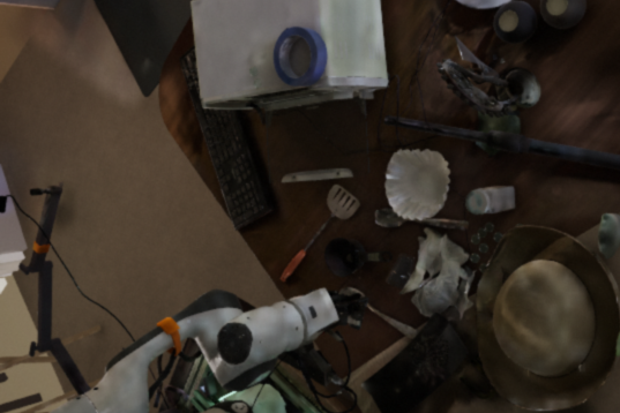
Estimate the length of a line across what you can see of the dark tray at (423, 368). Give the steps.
True size ~ 10.3 cm
Opposite edges: (398, 353), (435, 389)
Size in pixels = sqrt((435 - 398)**2 + (389 - 353)**2) = 52 px
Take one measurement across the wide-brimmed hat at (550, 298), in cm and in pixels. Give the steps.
True size ~ 31.4 cm
Opposite edges: (550, 228), (550, 410)
Size in pixels = 410 - 228 = 182 px
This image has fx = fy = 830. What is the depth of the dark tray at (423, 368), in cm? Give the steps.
Depth = focal length * true size / size in pixels = 830 * 10.3 / 52 = 164.4 cm
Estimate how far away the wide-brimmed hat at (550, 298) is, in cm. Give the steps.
Depth = focal length * true size / size in pixels = 830 * 31.4 / 182 = 143.2 cm
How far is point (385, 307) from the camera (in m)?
1.707
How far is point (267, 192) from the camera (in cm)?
187.2
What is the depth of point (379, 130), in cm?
168.7
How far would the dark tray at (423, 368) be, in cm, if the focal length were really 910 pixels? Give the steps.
Depth = focal length * true size / size in pixels = 910 * 10.3 / 52 = 180.2 cm
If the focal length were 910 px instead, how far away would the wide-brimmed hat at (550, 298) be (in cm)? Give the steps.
Depth = focal length * true size / size in pixels = 910 * 31.4 / 182 = 157.0 cm
